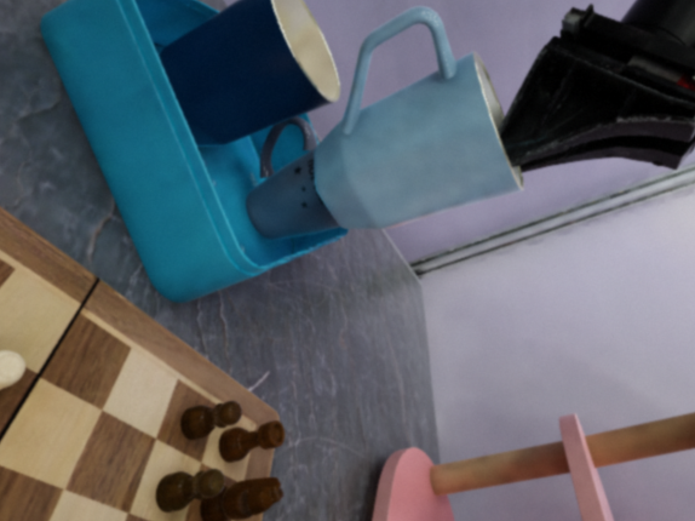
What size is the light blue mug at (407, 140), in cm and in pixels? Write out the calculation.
Real span ≈ 10.4 cm
Edges: (376, 29), (429, 216)
Span in pixels = sqrt((429 - 376)^2 + (216 - 29)^2) = 194 px
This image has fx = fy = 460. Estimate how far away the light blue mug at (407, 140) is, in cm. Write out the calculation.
Distance from the camera = focal length * real span / span in pixels = 460 * 10.4 / 194 = 24.7 cm
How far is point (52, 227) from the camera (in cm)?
22.6
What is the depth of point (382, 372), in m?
0.541
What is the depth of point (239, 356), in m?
0.320
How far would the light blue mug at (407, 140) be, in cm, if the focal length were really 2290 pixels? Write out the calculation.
Distance from the camera = focal length * real span / span in pixels = 2290 * 10.4 / 194 = 122.8 cm
